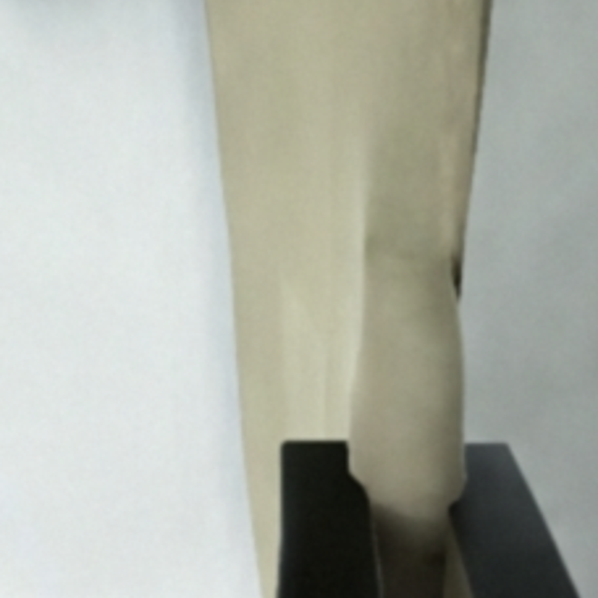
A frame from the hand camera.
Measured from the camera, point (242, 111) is 17.4 centimetres away.
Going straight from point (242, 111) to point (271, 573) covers 8.7 centimetres.
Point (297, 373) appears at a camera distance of 15.9 centimetres.
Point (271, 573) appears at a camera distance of 20.5 centimetres.
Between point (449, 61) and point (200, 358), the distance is 14.0 centimetres.
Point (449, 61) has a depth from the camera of 9.2 centimetres.
